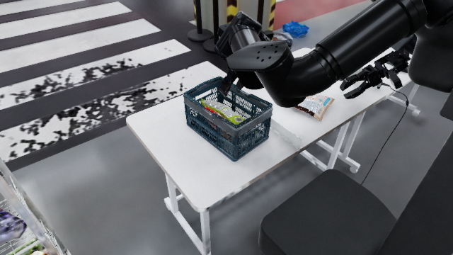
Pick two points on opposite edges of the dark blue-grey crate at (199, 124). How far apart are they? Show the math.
Physical span ≈ 35.3 cm
Edges: (194, 87), (263, 142)
Apparent span = √((263 - 194)² + (142 - 87)²) = 88 px
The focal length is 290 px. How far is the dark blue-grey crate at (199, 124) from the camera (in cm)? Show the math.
Depth = focal length × physical span / apparent span = 290 × 35.3 / 88 = 116.3 cm
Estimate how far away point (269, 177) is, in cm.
200.3
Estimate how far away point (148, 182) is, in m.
1.96
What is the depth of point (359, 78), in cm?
128.5
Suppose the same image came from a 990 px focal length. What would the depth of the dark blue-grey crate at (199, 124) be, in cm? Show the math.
Depth = focal length × physical span / apparent span = 990 × 35.3 / 88 = 397.1 cm
